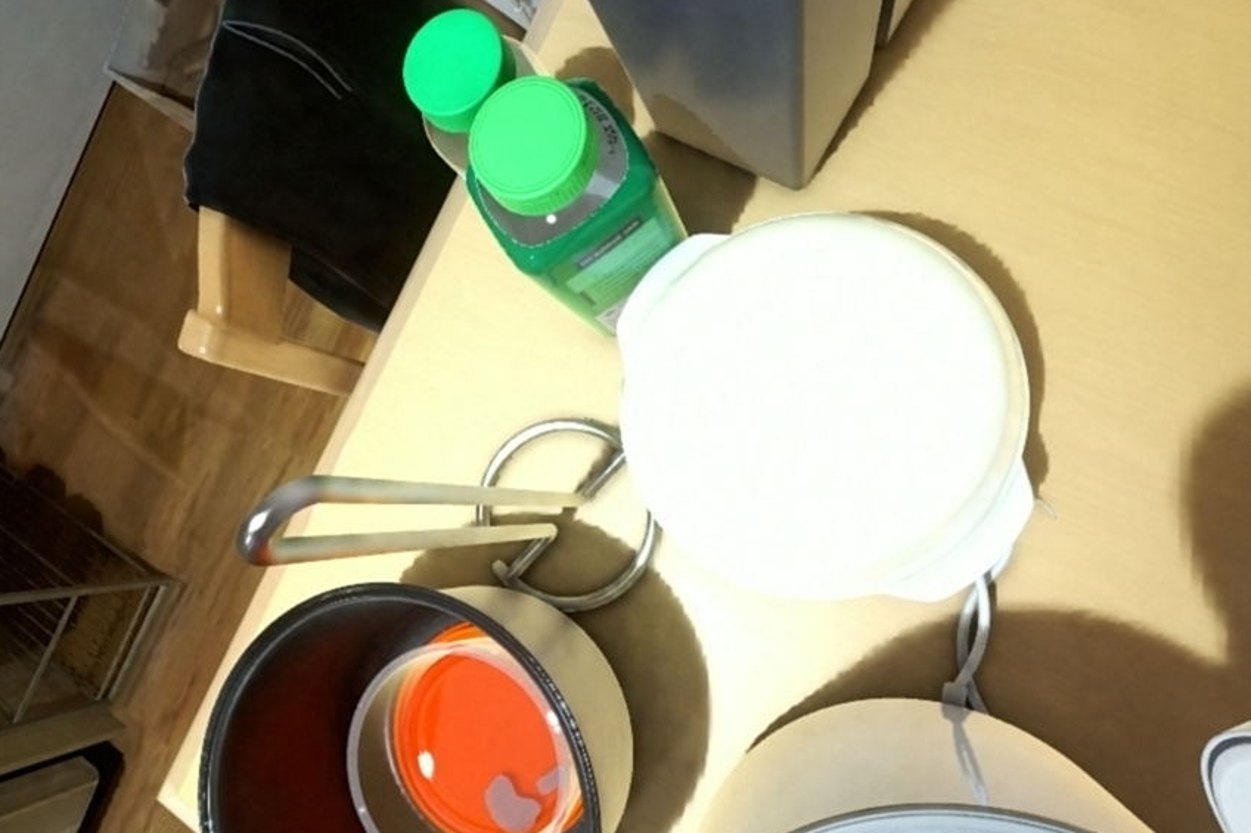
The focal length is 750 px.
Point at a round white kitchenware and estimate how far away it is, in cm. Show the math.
Location: (838, 373)
Opposite edges: (619, 406), (1029, 406)
Apparent size = 1029 - 619 = 410 px
Real size ≈ 19.6 cm
Depth = focal length × real size / apparent size = 750 × 19.6 / 410 = 35.9 cm
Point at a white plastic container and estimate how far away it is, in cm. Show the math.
Location: (964, 568)
Opposite edges: (911, 599), (1032, 488)
Apparent size = √((1032 - 911)² + (599 - 488)²) = 164 px
Real size ≈ 8.0 cm
Depth = focal length × real size / apparent size = 750 × 8.0 / 164 = 36.6 cm
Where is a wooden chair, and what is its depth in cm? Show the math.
Location: (229, 330)
Opposite edges: (259, 374), (292, 249)
Apparent size = √((292 - 259)² + (374 - 249)²) = 129 px
Real size ≈ 9.6 cm
Depth = focal length × real size / apparent size = 750 × 9.6 / 129 = 55.8 cm
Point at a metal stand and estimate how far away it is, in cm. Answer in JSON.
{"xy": [266, 552], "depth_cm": 23.6}
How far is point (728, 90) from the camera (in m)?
0.400
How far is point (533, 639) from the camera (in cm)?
42.1
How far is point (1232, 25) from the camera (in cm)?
43.0
